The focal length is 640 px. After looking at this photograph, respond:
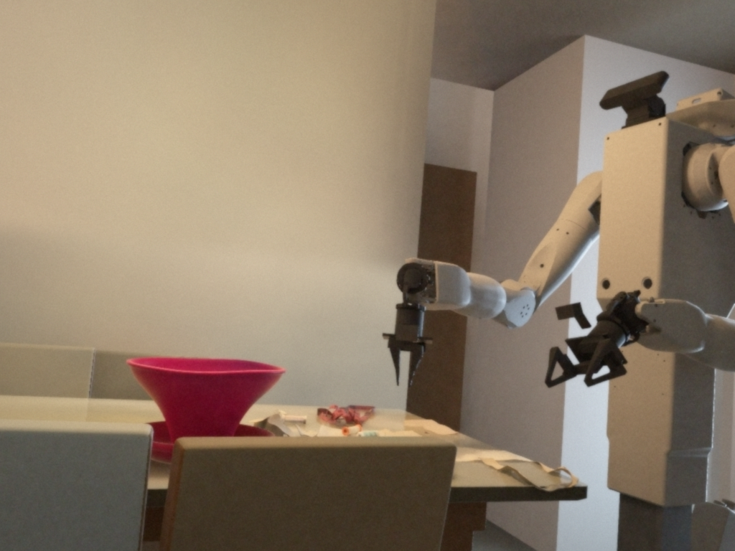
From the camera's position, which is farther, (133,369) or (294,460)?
(133,369)

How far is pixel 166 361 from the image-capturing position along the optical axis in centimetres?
122.3

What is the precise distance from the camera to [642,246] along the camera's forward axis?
147.9cm

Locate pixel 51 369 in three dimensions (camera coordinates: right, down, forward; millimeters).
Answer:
(-884, 262, 1781)

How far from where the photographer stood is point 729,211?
5.095 ft

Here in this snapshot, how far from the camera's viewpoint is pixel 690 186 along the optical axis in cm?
146.1

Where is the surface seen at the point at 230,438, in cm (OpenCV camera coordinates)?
(-15.8, 18.7, 73.3)

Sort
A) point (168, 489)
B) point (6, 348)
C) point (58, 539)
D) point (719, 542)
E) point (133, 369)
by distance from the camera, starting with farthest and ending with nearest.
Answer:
point (6, 348) → point (719, 542) → point (133, 369) → point (168, 489) → point (58, 539)

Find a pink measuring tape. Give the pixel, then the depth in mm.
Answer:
(345, 415), 1603 mm

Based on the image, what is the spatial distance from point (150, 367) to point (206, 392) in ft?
0.319

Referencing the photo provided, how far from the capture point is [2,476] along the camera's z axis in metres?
0.632

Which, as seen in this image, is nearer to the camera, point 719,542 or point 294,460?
point 294,460

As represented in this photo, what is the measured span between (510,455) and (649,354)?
0.436 m

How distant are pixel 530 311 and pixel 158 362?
3.073 feet

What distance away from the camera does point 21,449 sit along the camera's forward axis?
63.5cm

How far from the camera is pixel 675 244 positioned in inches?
57.38

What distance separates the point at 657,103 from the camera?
153.4 centimetres

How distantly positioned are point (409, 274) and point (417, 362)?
0.180 meters
